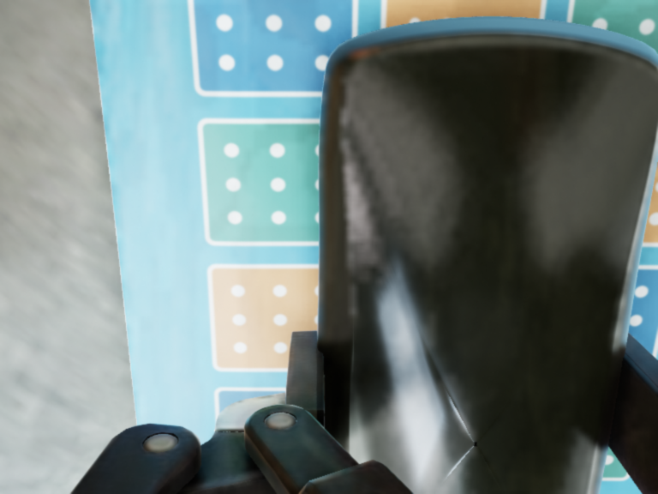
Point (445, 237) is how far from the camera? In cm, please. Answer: Approximately 12.7 cm.
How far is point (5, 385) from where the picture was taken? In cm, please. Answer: Approximately 22.8 cm.
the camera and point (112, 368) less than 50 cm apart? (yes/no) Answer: Yes.
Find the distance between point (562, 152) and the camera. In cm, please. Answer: Approximately 12.2 cm.
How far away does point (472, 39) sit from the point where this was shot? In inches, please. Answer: Approximately 4.7 in.
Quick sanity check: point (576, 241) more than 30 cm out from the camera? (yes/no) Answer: No.
